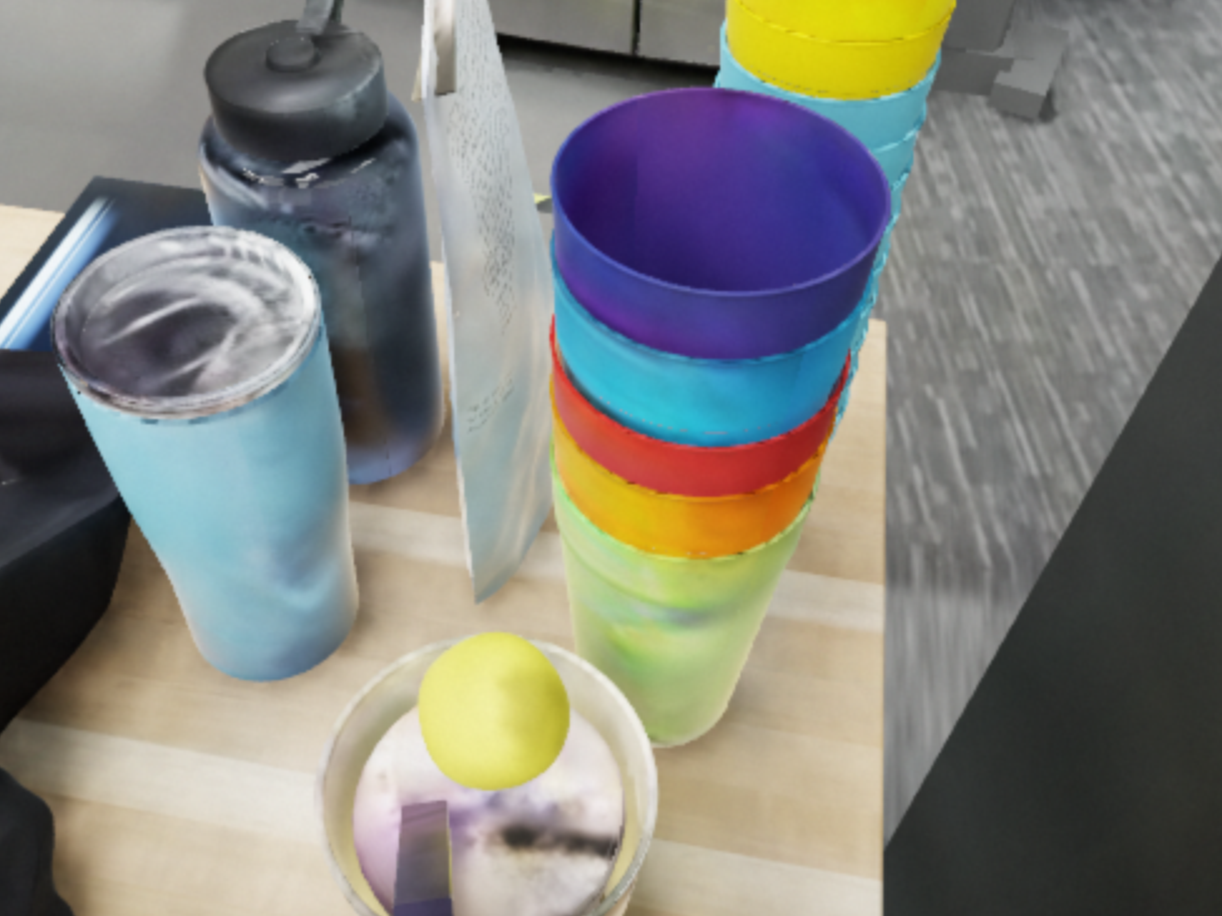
**Question:** Would you say the purple cup at <718, 176> is wider than 20 centimetres?
**Answer:** No.

**Question:** Identify the one closer to the camera: the red cup at <731, 478> or the white pouch at <480, 232>.
**Answer:** red cup

**Question:** I'd like the distance from the camera to the purple cup at <718, 176>. Answer in cm.
**Answer:** 35.7

